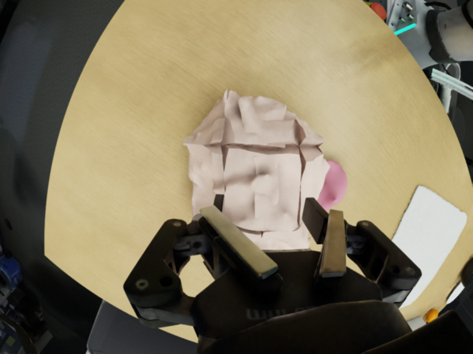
Estimate how far the surface at 372,219 sits to the left or right of the gripper tips.
1) 25.0 centimetres left
2) 25.0 centimetres right
-> 2)
Left of the end effector or right of it, where's the surface at 118,200?
1) right
2) left
-> 2)
Would moving the gripper 30 centimetres in its pointing direction leave it still before the surface at 254,42?
1) Yes
2) No
-> 2)
Along the gripper's forward direction, how far do the fingertips have left to the surface at 372,219?
1) 28.7 centimetres
2) 57.2 centimetres
3) 14.4 centimetres
4) 114.1 centimetres
-> 3)
